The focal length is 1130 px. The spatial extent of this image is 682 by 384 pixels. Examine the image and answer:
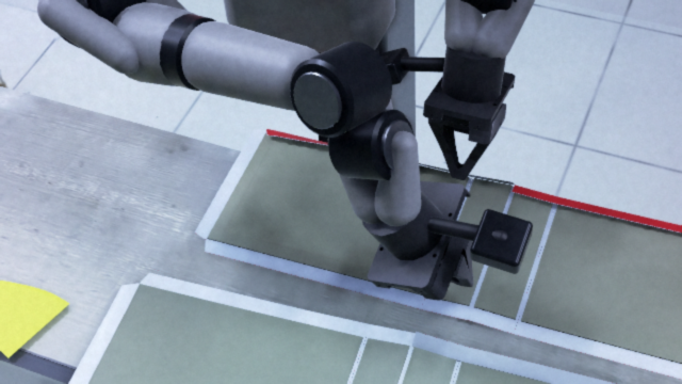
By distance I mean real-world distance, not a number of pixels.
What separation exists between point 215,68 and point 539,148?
1.453 m

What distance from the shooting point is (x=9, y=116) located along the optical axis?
1286 mm

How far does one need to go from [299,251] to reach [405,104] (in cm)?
38.5

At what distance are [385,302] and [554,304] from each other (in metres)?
0.160

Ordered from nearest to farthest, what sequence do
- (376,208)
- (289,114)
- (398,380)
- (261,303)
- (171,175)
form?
1. (376,208)
2. (398,380)
3. (261,303)
4. (171,175)
5. (289,114)

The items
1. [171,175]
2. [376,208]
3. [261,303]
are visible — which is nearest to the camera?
[376,208]

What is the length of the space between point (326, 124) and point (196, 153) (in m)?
0.382

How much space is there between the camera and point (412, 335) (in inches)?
41.24

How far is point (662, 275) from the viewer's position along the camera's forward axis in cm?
108.5

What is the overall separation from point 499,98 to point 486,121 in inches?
1.74

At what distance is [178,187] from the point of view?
3.935ft

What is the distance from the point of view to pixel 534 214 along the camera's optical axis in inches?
44.97

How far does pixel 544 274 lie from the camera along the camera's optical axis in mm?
1094

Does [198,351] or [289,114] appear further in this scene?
[289,114]

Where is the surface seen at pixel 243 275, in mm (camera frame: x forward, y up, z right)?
(1118, -83, -96)

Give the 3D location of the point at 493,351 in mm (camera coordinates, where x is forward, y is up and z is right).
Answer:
(1043, -147, 141)

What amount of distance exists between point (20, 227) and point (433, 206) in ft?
1.516

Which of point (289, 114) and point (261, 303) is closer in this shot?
point (261, 303)

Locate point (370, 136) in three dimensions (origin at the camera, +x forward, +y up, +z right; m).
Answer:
(0.898, 0.044, 0.023)

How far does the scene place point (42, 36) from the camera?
261.6cm

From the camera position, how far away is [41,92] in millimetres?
2492

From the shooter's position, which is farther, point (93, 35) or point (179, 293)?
point (179, 293)

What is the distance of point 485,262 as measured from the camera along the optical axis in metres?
0.932
